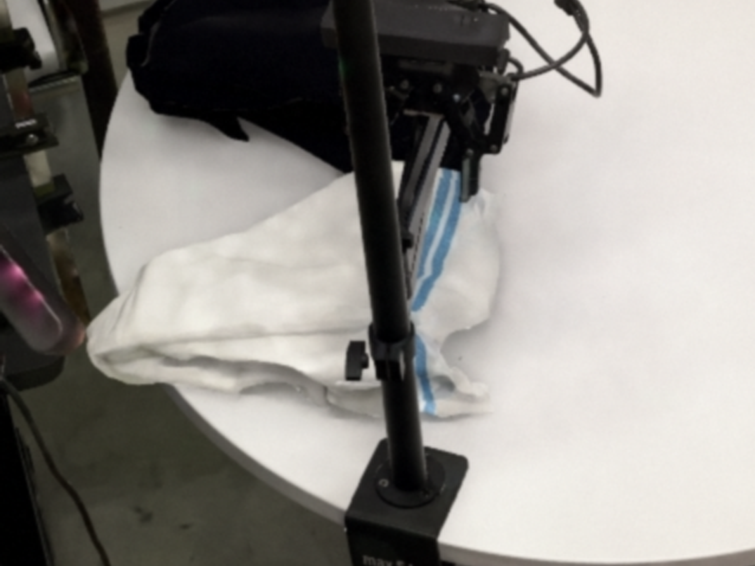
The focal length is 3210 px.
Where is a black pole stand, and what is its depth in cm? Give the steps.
Location: (412, 499)
Edge pixels: (369, 461), (461, 485)
Apparent span = √((461 − 369)² + (485 − 461)²) = 95 px
Real span ≈ 7.9 cm
Depth = focal length × real span / apparent span = 3210 × 7.9 / 95 = 266.9 cm
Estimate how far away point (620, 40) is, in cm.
286.3
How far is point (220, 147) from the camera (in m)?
2.79
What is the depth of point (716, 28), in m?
2.87
